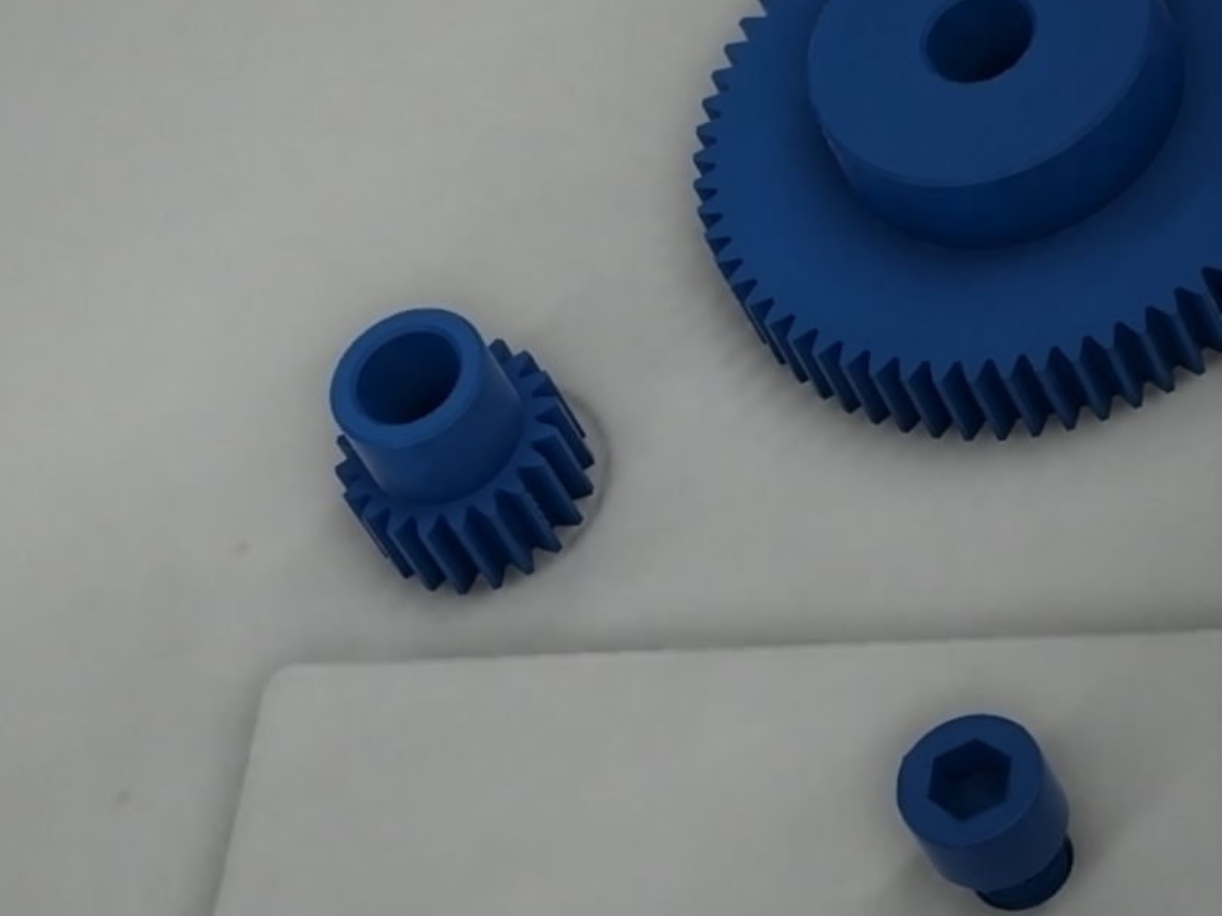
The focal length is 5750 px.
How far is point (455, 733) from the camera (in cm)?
51.6
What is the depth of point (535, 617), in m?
0.54
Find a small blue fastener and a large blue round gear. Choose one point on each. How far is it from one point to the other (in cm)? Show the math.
Small blue fastener: at (993, 816), depth ≈ 47.2 cm
Large blue round gear: at (1043, 234), depth ≈ 52.6 cm
Gap in the image plane ≈ 5.1 cm
Depth gap = 52.6 − 47.2 = 5.4 cm
Distance = √(gap in the image plane² + depth gap²) = √(5.1² + 5.4²) = 7.4 cm
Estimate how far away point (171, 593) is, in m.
0.56
